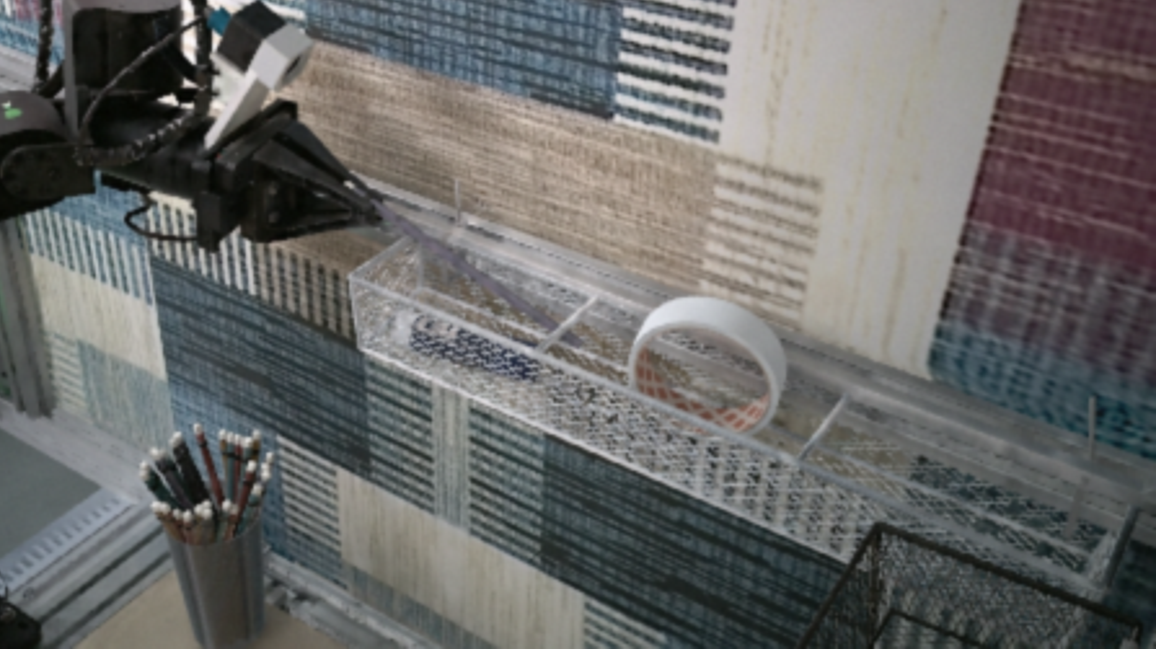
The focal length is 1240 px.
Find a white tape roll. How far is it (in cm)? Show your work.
Location: (665, 321)
Edge pixels: (641, 329), (783, 388)
Apparent span = √((783 - 641)² + (388 - 329)²) = 154 px
True span ≈ 8.4 cm
Distance from the camera = focal length × true span / apparent span = 1240 × 8.4 / 154 = 67.6 cm
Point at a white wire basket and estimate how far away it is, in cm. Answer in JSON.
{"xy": [1095, 567], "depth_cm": 63.0}
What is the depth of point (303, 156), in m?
0.783
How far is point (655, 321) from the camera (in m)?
0.696
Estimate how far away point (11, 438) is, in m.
1.259
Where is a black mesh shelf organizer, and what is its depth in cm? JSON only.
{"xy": [872, 585], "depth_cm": 63.1}
